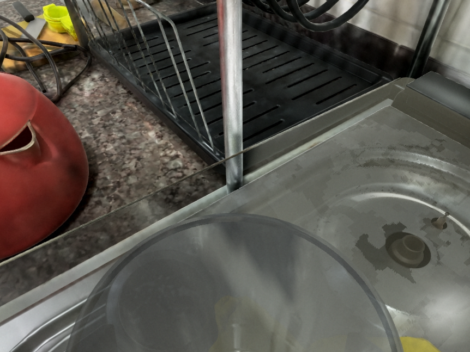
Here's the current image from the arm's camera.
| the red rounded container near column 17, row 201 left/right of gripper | left |
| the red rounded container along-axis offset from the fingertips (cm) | 17.0 |
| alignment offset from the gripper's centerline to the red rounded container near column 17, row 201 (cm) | left 17.3 / down 2.6 |
